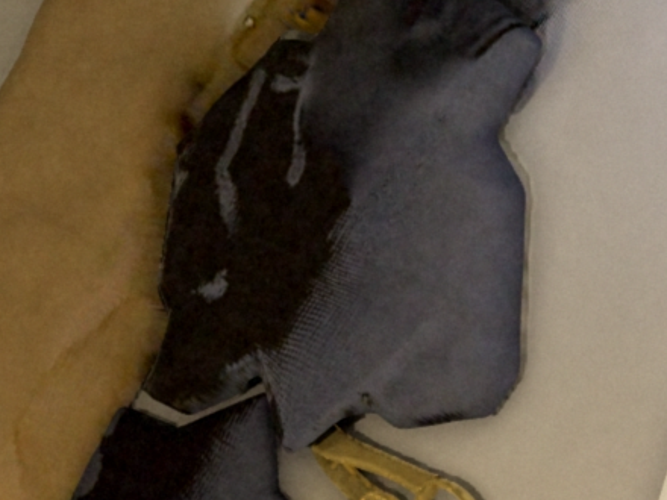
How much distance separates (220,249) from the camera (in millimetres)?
1460

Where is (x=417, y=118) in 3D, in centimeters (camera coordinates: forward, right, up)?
(141.7, 3.3, 5.1)

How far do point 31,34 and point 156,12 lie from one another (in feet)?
0.238

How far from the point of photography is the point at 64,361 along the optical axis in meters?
1.500

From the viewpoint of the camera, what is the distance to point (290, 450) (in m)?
1.417

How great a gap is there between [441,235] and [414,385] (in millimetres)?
59

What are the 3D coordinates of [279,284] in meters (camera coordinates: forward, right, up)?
(1.437, -0.021, -0.014)

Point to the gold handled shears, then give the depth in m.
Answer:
(341,471), 1.411 m

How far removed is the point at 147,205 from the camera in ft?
4.933

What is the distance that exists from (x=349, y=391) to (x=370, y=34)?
0.146m

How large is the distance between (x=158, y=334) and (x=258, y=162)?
0.281 feet

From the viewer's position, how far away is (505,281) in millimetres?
1382

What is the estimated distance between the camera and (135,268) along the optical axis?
149.7cm

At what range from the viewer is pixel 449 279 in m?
1.386

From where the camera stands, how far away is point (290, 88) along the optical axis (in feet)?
4.800
